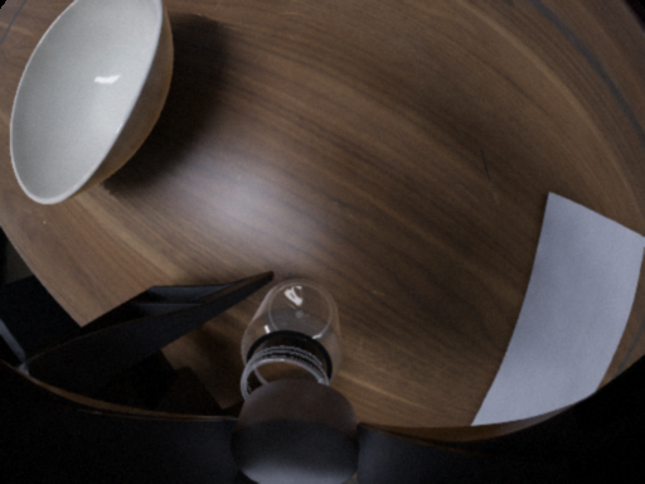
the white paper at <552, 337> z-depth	0.170 meters.
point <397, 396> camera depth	0.177 meters.
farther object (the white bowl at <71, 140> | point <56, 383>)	The white bowl at <71, 140>.
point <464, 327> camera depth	0.168 meters.
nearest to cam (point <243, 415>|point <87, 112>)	Point <243, 415>.
